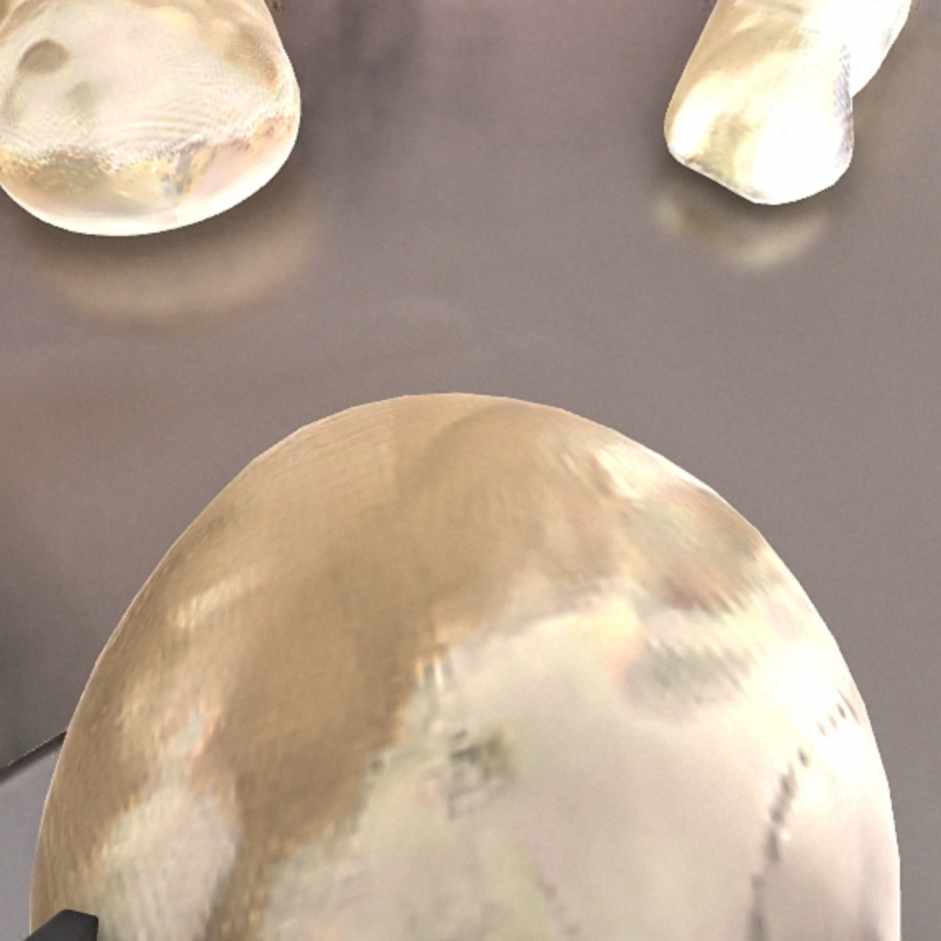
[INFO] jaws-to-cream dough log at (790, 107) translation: right 3.2 inches / up 2.5 inches / forward 8.1 inches
